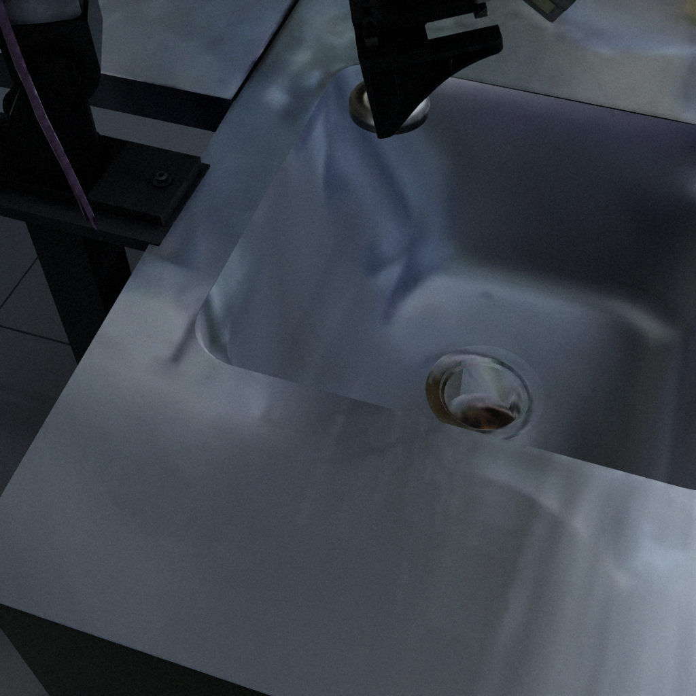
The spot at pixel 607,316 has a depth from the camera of 0.921 m.
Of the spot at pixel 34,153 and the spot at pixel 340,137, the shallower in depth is the spot at pixel 34,153.
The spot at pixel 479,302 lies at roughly 0.931 m from the camera.
